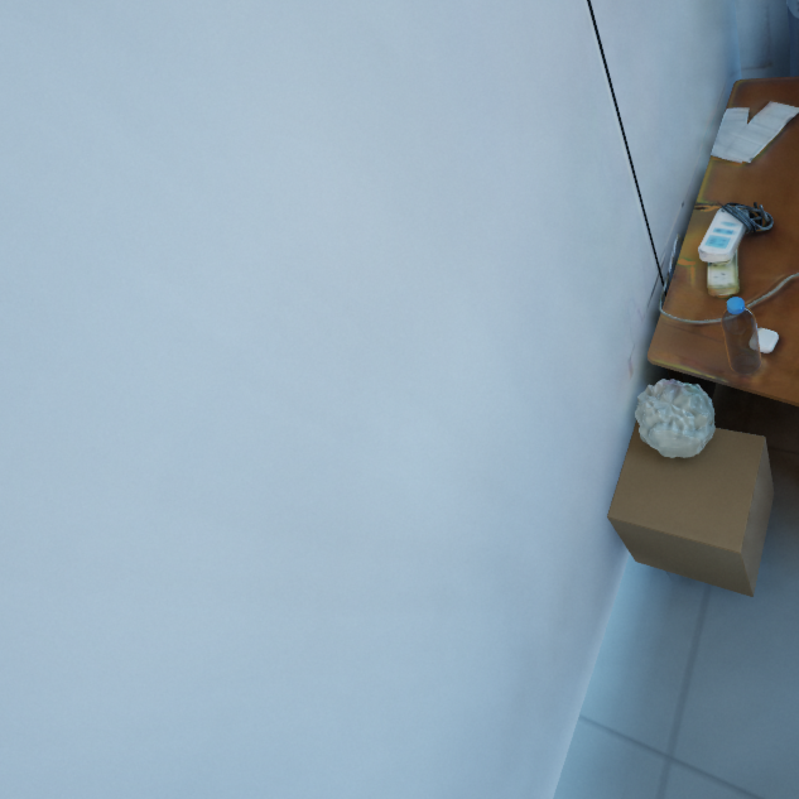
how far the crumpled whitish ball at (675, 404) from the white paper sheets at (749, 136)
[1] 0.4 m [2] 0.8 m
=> [2]
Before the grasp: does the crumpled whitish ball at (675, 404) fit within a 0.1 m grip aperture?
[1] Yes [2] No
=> [2]
